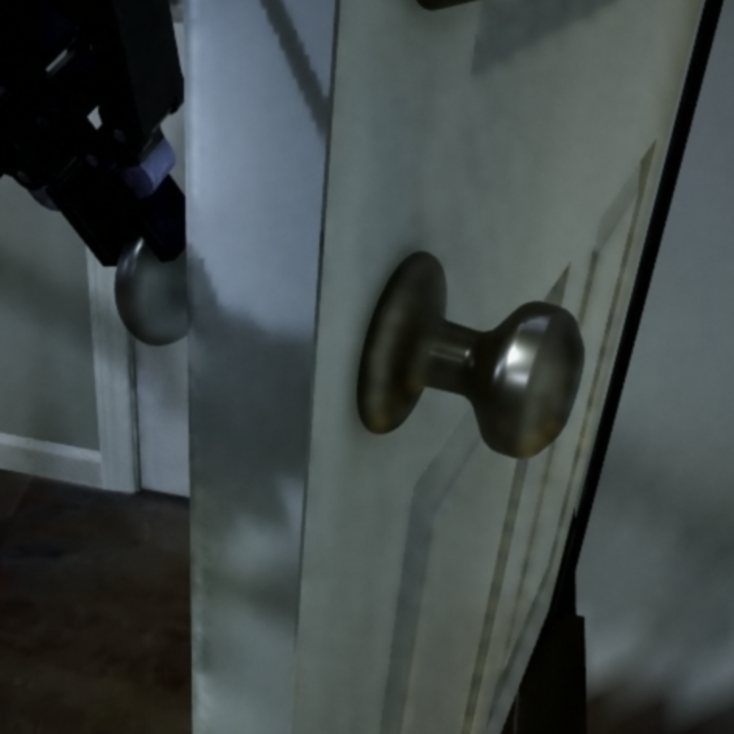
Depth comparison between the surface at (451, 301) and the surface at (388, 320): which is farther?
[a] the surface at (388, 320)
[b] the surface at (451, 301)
b
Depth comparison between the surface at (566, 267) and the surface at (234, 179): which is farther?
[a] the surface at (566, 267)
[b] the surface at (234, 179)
a
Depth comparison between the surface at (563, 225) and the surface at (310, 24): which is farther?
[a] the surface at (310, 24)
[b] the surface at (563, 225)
b
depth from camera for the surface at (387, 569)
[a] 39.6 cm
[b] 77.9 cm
a
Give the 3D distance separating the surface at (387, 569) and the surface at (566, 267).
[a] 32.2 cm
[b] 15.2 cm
a
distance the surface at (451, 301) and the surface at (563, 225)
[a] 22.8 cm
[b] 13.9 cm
a
